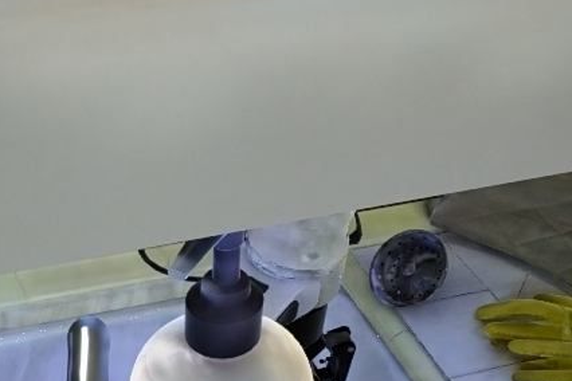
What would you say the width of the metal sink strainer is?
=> Approximately 86 mm.
